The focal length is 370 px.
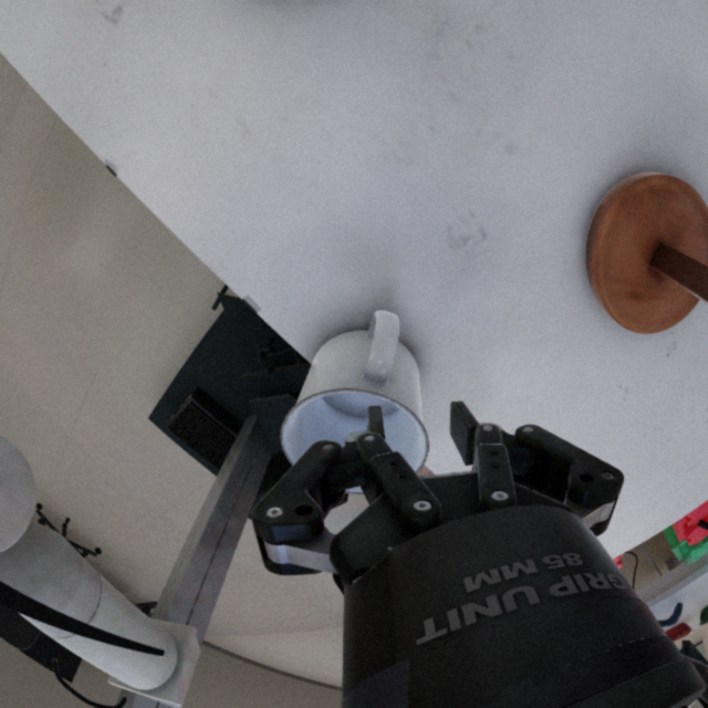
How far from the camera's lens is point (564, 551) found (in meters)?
0.056

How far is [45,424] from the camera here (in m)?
1.346

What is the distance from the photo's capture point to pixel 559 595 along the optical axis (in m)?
0.045

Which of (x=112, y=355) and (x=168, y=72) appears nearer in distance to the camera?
(x=168, y=72)

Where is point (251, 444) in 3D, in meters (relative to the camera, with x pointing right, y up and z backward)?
(-0.242, -0.213, -0.824)

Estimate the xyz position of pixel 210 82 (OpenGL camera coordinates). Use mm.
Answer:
(-116, 220, -223)

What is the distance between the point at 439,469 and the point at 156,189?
412 millimetres

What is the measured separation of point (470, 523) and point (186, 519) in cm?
182.1

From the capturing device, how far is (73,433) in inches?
52.19

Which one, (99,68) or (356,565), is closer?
(356,565)

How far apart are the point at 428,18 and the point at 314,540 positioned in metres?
0.326

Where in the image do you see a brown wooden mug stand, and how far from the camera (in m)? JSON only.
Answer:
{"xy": [639, 276], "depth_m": 0.238}

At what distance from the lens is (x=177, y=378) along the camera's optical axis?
3.141 ft

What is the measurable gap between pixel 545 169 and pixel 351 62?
0.170 m

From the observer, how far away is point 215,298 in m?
0.910

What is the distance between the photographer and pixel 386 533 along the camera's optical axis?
4.02 inches

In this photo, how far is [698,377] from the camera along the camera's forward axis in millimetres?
297

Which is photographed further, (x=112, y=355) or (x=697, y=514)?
(x=112, y=355)
